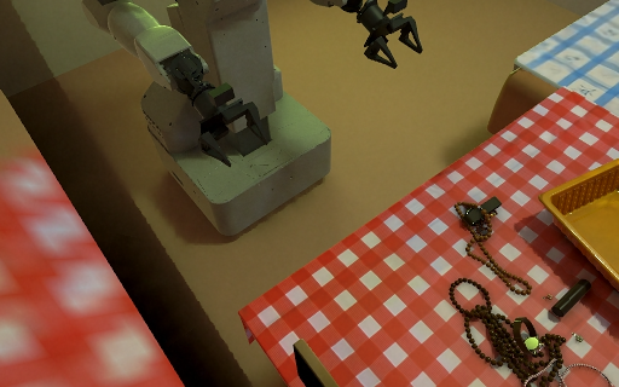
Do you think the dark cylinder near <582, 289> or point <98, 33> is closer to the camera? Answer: dark cylinder near <582, 289>
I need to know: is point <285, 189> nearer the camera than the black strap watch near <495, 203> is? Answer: No
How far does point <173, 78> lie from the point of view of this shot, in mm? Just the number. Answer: 938
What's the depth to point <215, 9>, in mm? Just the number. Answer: 1071
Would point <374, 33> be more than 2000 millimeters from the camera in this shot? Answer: No
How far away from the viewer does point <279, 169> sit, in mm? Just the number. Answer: 1519
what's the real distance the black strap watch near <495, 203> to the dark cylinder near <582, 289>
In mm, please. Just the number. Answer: 181
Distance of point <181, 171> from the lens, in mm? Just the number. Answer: 1545
